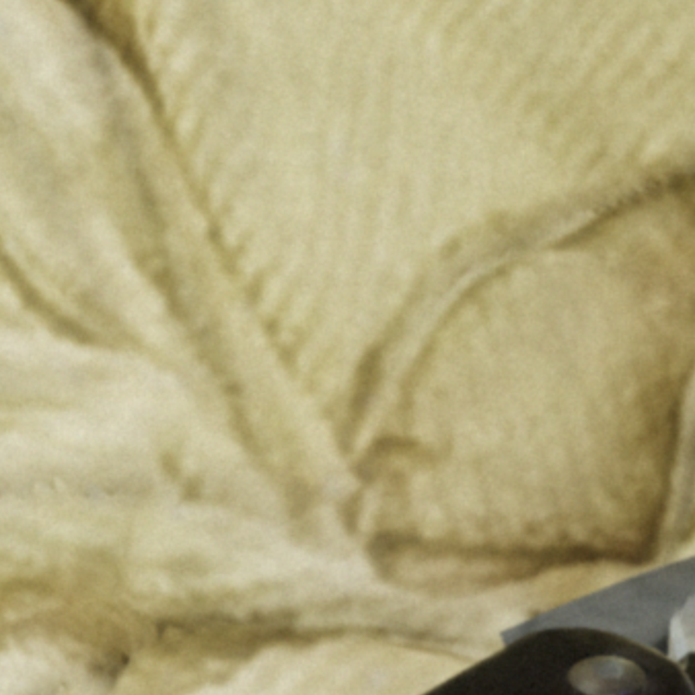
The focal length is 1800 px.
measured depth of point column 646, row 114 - 0.33m
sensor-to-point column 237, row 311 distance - 0.31m
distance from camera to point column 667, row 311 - 0.34m
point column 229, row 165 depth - 0.32m
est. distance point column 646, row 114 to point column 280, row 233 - 0.07m
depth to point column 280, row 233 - 0.31m
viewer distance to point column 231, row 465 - 0.29m
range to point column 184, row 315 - 0.31m
